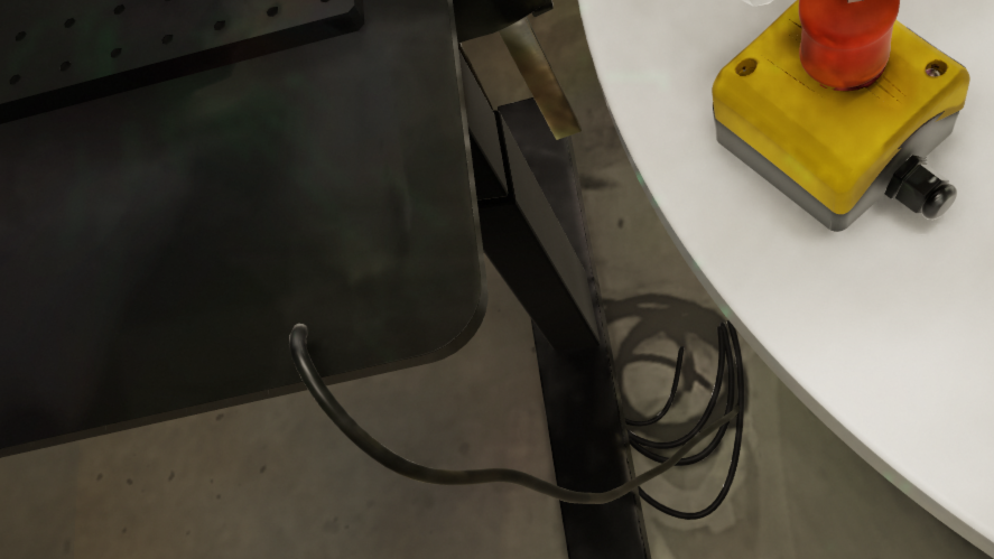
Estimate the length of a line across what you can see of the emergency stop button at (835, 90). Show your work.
Real size ≈ 10.5 cm
Edge pixels: (769, 25), (952, 204)
Apparent size = √((952 − 769)² + (204 − 25)²) = 256 px
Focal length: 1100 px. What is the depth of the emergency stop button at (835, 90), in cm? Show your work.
Distance from the camera = focal length × real size / apparent size = 1100 × 10.5 / 256 = 45.1 cm
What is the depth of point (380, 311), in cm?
42.1
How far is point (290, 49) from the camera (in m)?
0.493
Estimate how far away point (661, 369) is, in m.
1.208
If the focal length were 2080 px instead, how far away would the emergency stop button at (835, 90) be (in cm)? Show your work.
Distance from the camera = focal length × real size / apparent size = 2080 × 10.5 / 256 = 85.3 cm
